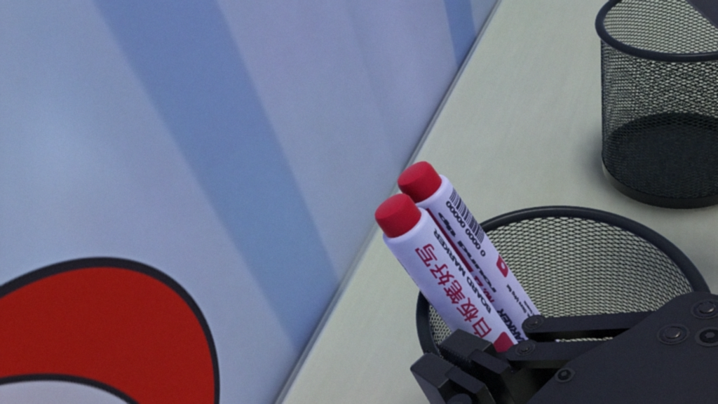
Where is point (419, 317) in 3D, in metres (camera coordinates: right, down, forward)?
(0.021, 0.039, 0.200)

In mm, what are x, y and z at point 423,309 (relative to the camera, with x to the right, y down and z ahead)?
(22, 37, 202)

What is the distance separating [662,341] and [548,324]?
3.4 cm

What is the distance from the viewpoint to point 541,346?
15.6cm

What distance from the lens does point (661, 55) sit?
0.280m

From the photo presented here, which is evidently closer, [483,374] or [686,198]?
[483,374]

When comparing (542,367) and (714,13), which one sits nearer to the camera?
(714,13)

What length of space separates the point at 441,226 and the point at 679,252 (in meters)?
0.078

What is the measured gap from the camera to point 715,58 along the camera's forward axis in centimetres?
27.1

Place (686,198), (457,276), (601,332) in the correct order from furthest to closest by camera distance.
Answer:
(686,198), (457,276), (601,332)

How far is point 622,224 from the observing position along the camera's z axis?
210 millimetres

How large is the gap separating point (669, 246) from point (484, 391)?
0.089m

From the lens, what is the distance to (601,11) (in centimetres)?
32.5

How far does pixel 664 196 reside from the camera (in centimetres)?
34.8

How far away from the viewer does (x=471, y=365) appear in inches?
6.55

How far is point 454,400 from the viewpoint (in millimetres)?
154

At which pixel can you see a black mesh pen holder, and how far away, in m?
[653,239], 0.201 m

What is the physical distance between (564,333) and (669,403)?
4.1cm
